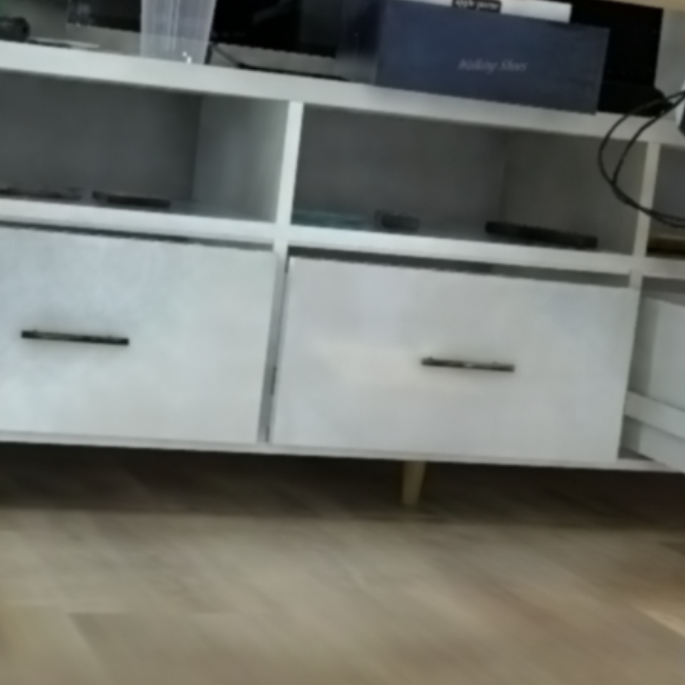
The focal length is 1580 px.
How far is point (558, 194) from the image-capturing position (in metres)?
2.493

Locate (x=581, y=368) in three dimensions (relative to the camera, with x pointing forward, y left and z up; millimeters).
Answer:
(2233, -332, -36)

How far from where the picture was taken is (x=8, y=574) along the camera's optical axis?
1.719 m

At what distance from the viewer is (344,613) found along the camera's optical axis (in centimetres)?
173.8

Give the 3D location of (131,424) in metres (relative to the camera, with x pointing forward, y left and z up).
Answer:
(2.029, 0.273, -0.105)

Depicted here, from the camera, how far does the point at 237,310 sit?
2.053m

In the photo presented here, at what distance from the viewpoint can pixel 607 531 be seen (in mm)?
2282

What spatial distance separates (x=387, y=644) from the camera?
165.1cm

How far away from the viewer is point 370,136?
2585mm

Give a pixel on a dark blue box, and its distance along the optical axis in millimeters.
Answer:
[421,48], 2056 millimeters

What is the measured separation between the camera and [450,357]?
2163 mm
